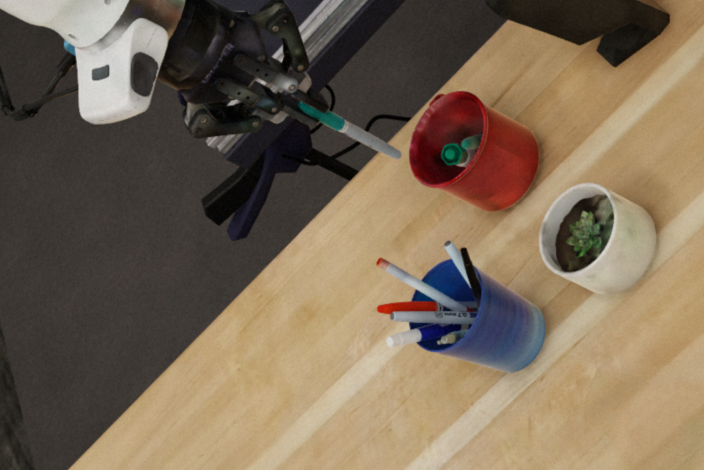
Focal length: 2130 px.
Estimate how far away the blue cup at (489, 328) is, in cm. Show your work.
Real span ≈ 7.0 cm
Edges: (468, 361), (514, 292)
Span in pixels = √((514 - 468)² + (361 - 292)²) = 83 px
Depth = focal length × real span / span in pixels = 2130 × 7.0 / 83 = 179.6 cm
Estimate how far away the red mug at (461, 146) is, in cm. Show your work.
Real span ≈ 11.3 cm
Edges: (417, 124), (532, 181)
Span in pixels = √((532 - 417)² + (181 - 124)²) = 128 px
Depth = focal length × real span / span in pixels = 2130 × 11.3 / 128 = 188.0 cm
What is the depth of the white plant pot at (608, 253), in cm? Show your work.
Real span ≈ 9.5 cm
Edges: (546, 213), (649, 265)
Span in pixels = √((649 - 546)² + (265 - 213)²) = 115 px
Depth = focal length × real span / span in pixels = 2130 × 9.5 / 115 = 176.0 cm
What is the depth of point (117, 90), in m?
1.569
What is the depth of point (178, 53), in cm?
160.3
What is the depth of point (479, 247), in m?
1.882
